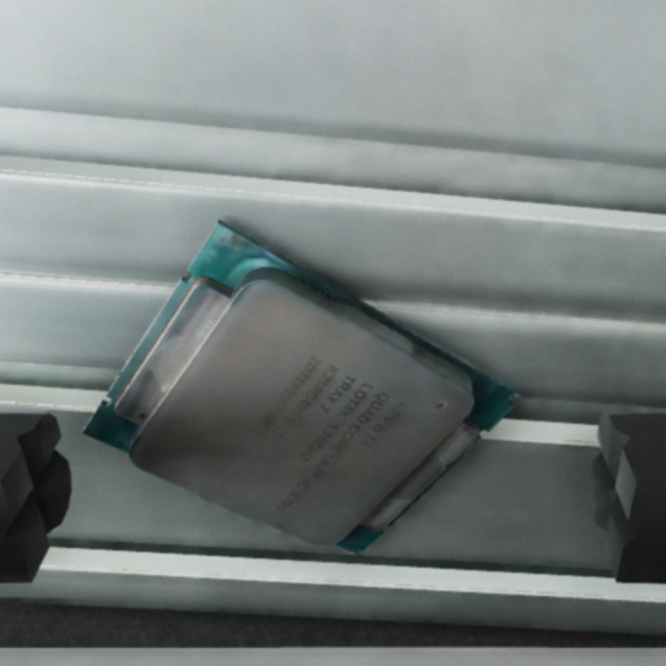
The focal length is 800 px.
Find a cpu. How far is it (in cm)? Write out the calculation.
Pixel: (204, 403)
Endpoints: (149, 326), (429, 487)
Size in the image = sqrt((429 - 149)**2 + (487 - 326)**2) = 323 px
Actual size ~ 5.1 cm
Distance from the camera = focal length * actual size / size in the image = 800 * 5.1 / 323 = 12.6 cm
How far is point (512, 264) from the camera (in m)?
0.110
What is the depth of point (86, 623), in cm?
14.9
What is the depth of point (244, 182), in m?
0.106
